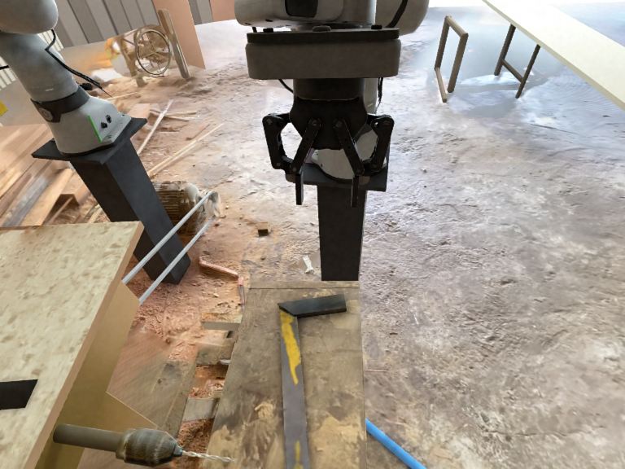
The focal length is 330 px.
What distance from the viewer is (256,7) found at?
0.262 m

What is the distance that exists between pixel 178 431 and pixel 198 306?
1.507 ft

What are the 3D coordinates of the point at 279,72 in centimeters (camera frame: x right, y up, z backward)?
(-2.6, 12.9, -26.3)

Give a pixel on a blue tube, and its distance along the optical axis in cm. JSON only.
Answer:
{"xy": [389, 441], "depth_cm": 98.5}

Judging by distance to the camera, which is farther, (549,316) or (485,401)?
(549,316)

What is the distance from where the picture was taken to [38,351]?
51.7 centimetres

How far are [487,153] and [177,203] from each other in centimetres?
178.9

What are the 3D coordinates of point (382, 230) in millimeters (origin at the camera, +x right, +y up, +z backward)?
(342, 18, -1608)

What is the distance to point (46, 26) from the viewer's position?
2.325ft

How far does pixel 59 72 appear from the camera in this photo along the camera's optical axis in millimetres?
808

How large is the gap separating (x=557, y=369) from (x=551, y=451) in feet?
0.898

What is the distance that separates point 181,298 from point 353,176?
1.237 metres

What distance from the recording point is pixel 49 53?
2.520ft

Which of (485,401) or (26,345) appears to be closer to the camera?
(26,345)

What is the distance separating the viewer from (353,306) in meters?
0.709

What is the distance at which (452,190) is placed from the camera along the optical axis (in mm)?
1785

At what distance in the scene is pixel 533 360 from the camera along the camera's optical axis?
3.792 ft

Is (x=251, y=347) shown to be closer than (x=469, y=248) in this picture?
Yes
